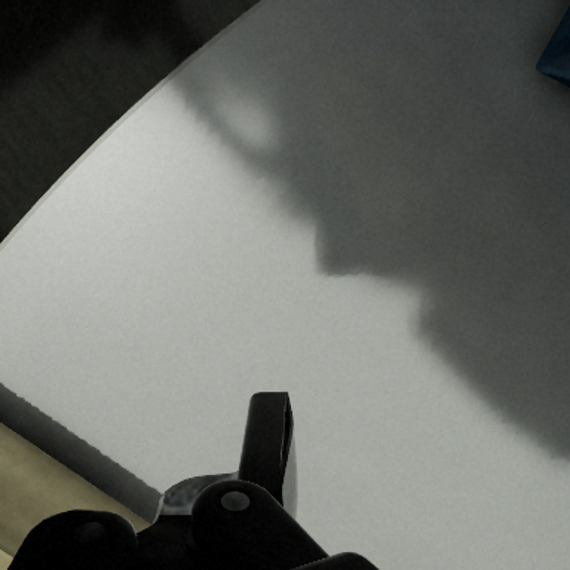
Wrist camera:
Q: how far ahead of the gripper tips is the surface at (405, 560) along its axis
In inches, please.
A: 3.8
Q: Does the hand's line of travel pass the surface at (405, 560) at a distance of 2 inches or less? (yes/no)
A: no
